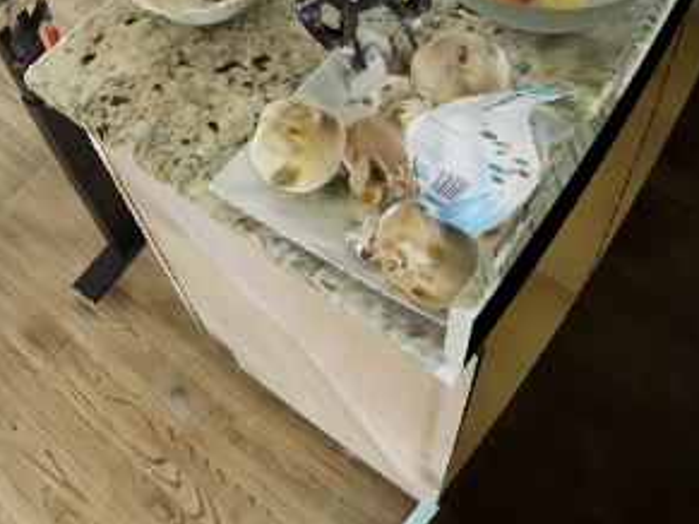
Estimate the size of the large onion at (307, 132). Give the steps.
True size ~ 8.8 cm
Edges: (264, 176), (331, 109)
Size in the image = sqrt((331 - 264)**2 + (176 - 109)**2) = 95 px
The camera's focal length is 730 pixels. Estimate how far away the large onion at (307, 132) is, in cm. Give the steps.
Distance = focal length * true size / size in the image = 730 * 8.8 / 95 = 67.6 cm
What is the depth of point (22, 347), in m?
1.73
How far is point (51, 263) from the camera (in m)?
1.86
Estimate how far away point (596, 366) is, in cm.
143.3
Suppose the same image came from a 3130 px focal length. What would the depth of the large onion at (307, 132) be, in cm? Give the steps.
Distance = focal length * true size / size in the image = 3130 * 8.8 / 95 = 289.9 cm
